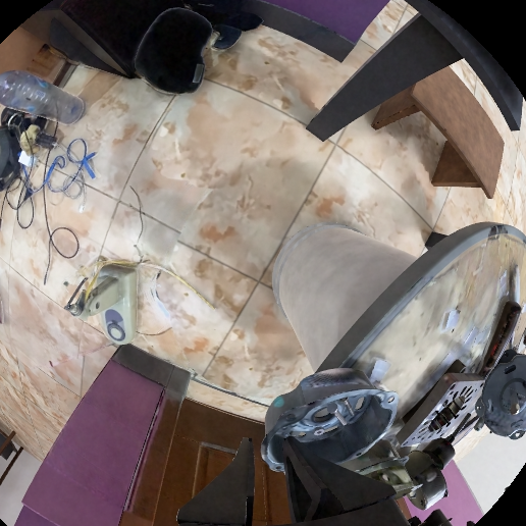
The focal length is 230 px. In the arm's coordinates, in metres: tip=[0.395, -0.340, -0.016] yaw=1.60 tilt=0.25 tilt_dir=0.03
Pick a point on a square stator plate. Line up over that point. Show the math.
Square stator plate: pixel (411, 431)
Spot straight below the gripper: (265, 420)
Error right in the picture ~ 0.122 m
Error up in the picture ~ -0.026 m
Picture right, in the arm's axes = (cos(yaw), sin(yaw)) = (cos(1.60), sin(1.60)) = (-0.029, 1.000)
Picture up, in the arm's axes = (-sin(yaw), cos(yaw)) = (-1.000, -0.029)
Move = error right * picture right + error up * picture up = 0.122 * (-0.029, 1.000) + (-0.026) * (-1.000, -0.029) = (0.022, 0.123) m
Goal = tip + move = (0.395, -0.340) + (0.022, 0.123) = (0.417, -0.217) m
Distance to move = sqrt(0.022**2 + 0.123**2) = 0.125 m
Lined up already (within 0.02 m)? 0.125 >= 0.02, so no
